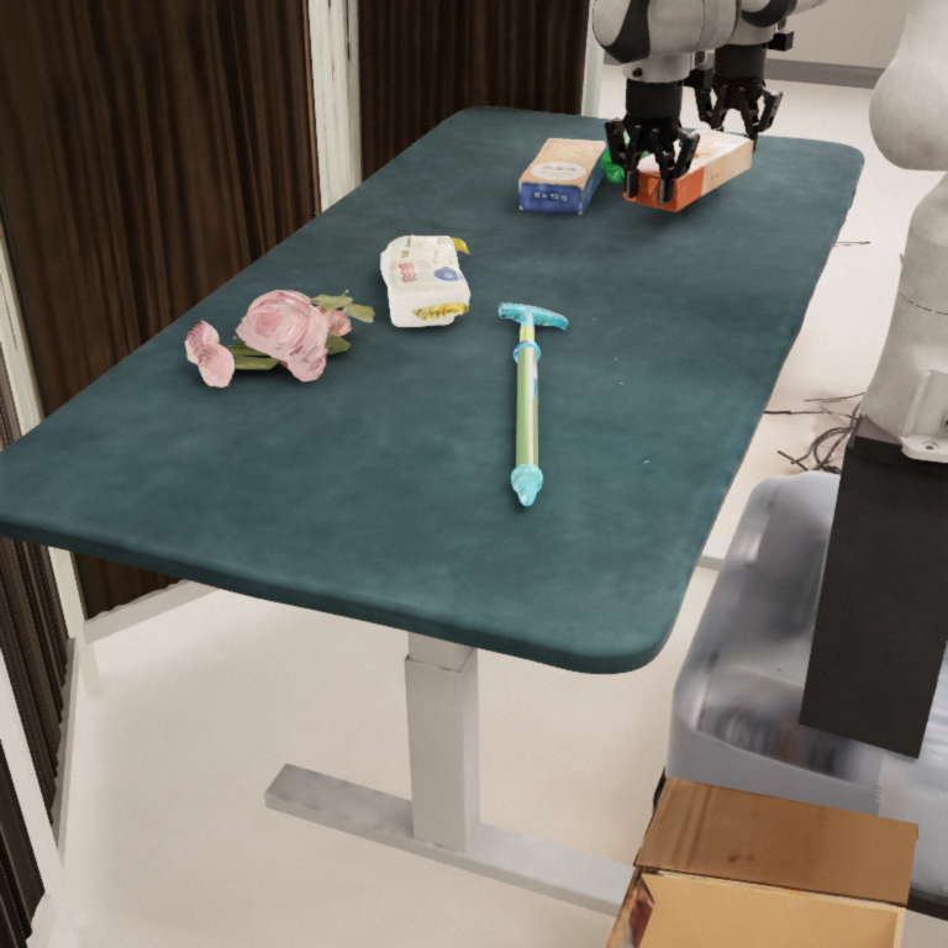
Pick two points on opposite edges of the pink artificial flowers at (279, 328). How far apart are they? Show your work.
Physical span ≈ 8.9 cm
Edge pixels: (277, 290), (282, 365)
Span in pixels = √((282 − 277)² + (365 − 290)²) = 75 px
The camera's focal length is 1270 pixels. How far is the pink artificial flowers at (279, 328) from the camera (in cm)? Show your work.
Distance = focal length × physical span / span in pixels = 1270 × 8.9 / 75 = 150.7 cm
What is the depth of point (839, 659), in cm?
145.7
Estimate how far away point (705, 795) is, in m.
1.39
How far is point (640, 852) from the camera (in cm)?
131.5
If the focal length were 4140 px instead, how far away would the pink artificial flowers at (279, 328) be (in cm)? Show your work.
Distance = focal length × physical span / span in pixels = 4140 × 8.9 / 75 = 491.3 cm
